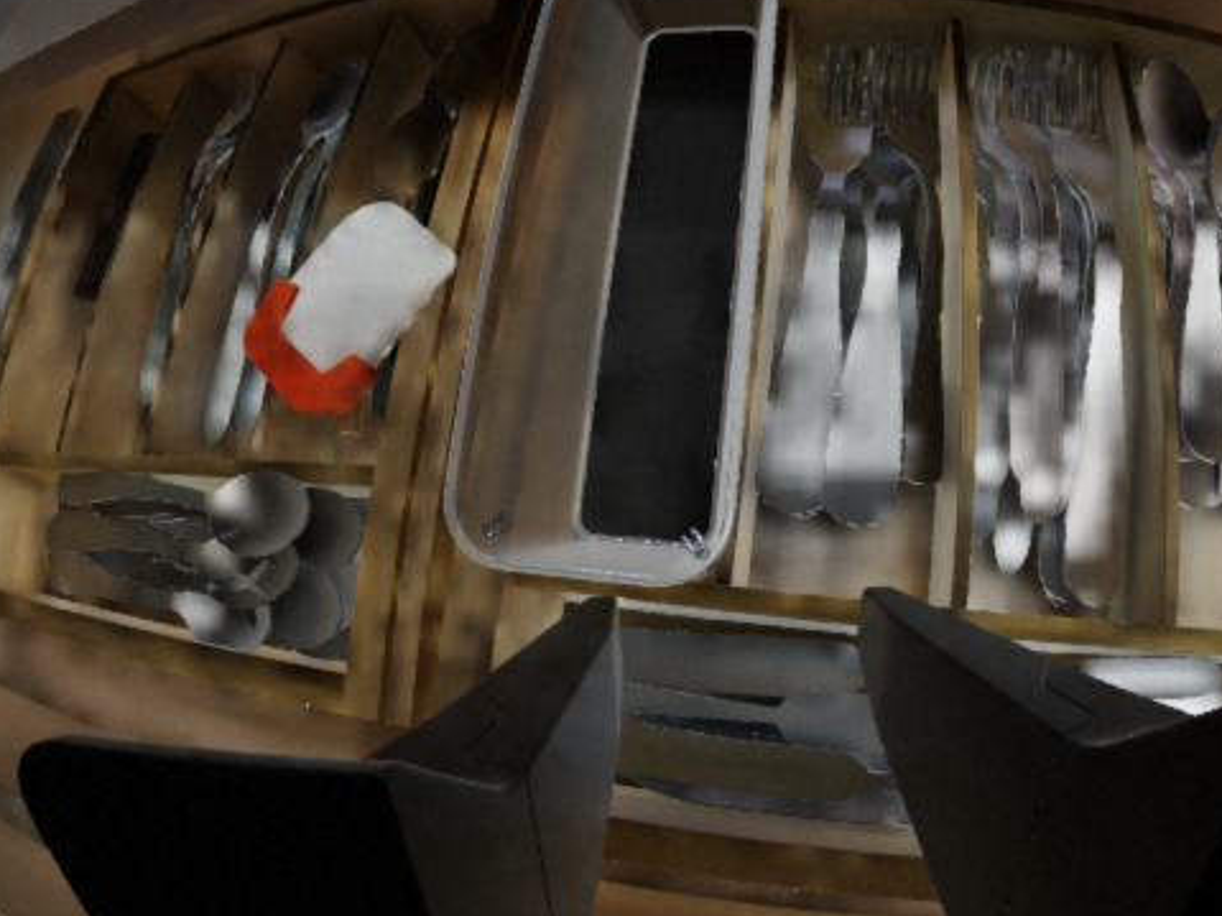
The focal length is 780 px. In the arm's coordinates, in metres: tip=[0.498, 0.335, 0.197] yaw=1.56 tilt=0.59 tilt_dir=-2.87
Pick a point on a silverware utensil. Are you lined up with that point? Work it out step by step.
Silverware utensil: pixel (871, 391)
Going straight down, the gripper lands at: (779, 649)
Offset right in the image ≈ 0.034 m
Offset up in the image ≈ 0.082 m
Image right, in the arm's axes = (cos(yaw), sin(yaw)) = (cos(1.56), sin(1.56)) = (0.011, 1.000)
Image up, in the arm's axes = (-sin(yaw), cos(yaw)) = (-1.000, 0.011)
Move = offset right × image right + offset up × image up = 0.034 × (0.011, 1.000) + 0.082 × (-1.000, 0.011) = (-0.082, 0.035) m
New position = tip + move = (0.498, 0.335) + (-0.082, 0.035) = (0.416, 0.370) m
Length of the move = √((-0.082)² + 0.035²) = 0.089 m
Lined up (within 0.02 m)? 0.089 ≥ 0.02, so no
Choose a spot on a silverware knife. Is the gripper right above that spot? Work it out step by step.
Silverware knife: pixel (779, 669)
Going straight down, the gripper lands at: (779, 649)
Offset right in the image ≈ -0.001 m
Offset up in the image ≈ -0.006 m
Image right, in the arm's axes = (cos(yaw), sin(yaw)) = (cos(1.56), sin(1.56)) = (0.011, 1.000)
Image up, in the arm's axes = (-sin(yaw), cos(yaw)) = (-1.000, 0.011)
Move = offset right × image right + offset up × image up = -0.001 × (0.011, 1.000) + (-0.006) × (-1.000, 0.011) = (0.006, -0.001) m
New position = tip + move = (0.498, 0.335) + (0.006, -0.001) = (0.504, 0.334) m
Length of the move = √(0.006² + (-0.001)²) = 0.006 m
Lined up (within 0.02 m)? 0.006 < 0.02, so yes
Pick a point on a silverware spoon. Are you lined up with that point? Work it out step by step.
Silverware spoon: pixel (1172, 98)
Going straight down, the gripper lands at: (779, 649)
Offset right in the image ≈ 0.177 m
Offset up in the image ≈ 0.199 m
Image right, in the arm's axes = (cos(yaw), sin(yaw)) = (cos(1.56), sin(1.56)) = (0.011, 1.000)
Image up, in the arm's axes = (-sin(yaw), cos(yaw)) = (-1.000, 0.011)
Move = offset right × image right + offset up × image up = 0.177 × (0.011, 1.000) + 0.199 × (-1.000, 0.011) = (-0.197, 0.179) m
New position = tip + move = (0.498, 0.335) + (-0.197, 0.179) = (0.301, 0.514) m
Length of the move = √((-0.197)² + 0.179²) = 0.266 m
Lined up (within 0.02 m)? 0.266 ≥ 0.02, so no
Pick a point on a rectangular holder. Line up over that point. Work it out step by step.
Rectangular holder: pixel (664, 95)
Going straight down, the gripper lands at: (779, 649)
Offset right in the image ≈ -0.028 m
Offset up in the image ≈ 0.203 m
Image right, in the arm's axes = (cos(yaw), sin(yaw)) = (cos(1.56), sin(1.56)) = (0.011, 1.000)
Image up, in the arm's axes = (-sin(yaw), cos(yaw)) = (-1.000, 0.011)
Move = offset right × image right + offset up × image up = -0.028 × (0.011, 1.000) + 0.203 × (-1.000, 0.011) = (-0.203, -0.026) m
New position = tip + move = (0.498, 0.335) + (-0.203, -0.026) = (0.295, 0.309) m
Length of the move = √((-0.203)² + (-0.026)²) = 0.205 m
Lined up before the move (within 0.02 m)? 0.205 ≥ 0.02, so no
